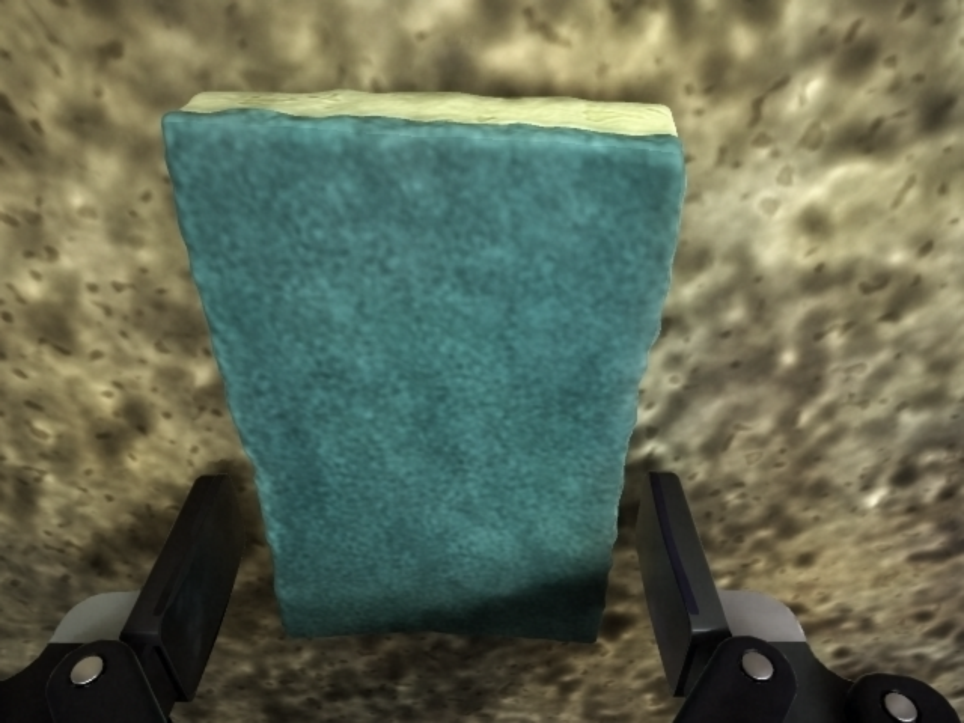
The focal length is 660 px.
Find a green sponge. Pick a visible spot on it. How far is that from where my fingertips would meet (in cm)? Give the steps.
Where the fingertips would meet: pixel (444, 464), depth ~ 15.3 cm
Green sponge: pixel (454, 497), depth ~ 12.5 cm
Ahead = object depth - fingertip depth = 12.5 - 15.3 = -2.8 cm
Right of the fingertips ~ 0.3 cm
Down from the fingertips ~ 0.2 cm
Distance = sqrt(ahead**2 + right**2 + down**2) = sqrt((-2.8)**2 + 0.3**2 + 0.2**2) = 2.8 cm
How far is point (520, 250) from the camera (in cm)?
9.4
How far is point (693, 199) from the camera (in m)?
0.11
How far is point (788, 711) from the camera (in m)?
0.10
